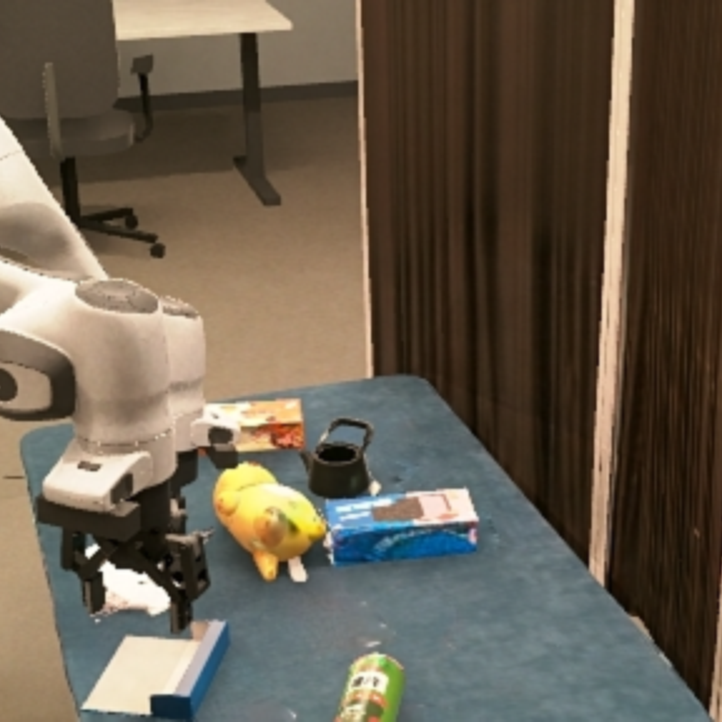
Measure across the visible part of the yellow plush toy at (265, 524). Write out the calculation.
Real span ≈ 10.7 cm
Endpoints: (241, 543), (303, 496)
Apparent span = √((303 - 241)² + (543 - 496)²) = 78 px
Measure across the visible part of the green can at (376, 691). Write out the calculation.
Real span ≈ 6.6 cm
Endpoints: (346, 684), (401, 698)
Apparent span = √((401 - 346)² + (698 - 684)²) = 57 px
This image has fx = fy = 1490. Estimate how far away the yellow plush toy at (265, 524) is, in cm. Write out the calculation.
Depth = focal length · real span / apparent span = 1490 · 10.7 / 78 = 204.4 cm
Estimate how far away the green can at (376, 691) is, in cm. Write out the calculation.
Depth = focal length · real span / apparent span = 1490 · 6.6 / 57 = 172.5 cm
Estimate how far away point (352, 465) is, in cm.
226.1
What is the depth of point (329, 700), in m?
1.806
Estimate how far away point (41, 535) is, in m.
2.162
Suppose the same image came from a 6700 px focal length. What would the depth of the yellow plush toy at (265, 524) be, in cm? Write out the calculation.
Depth = focal length · real span / apparent span = 6700 · 10.7 / 78 = 919.1 cm
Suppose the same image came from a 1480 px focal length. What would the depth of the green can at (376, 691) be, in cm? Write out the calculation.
Depth = focal length · real span / apparent span = 1480 · 6.6 / 57 = 171.4 cm
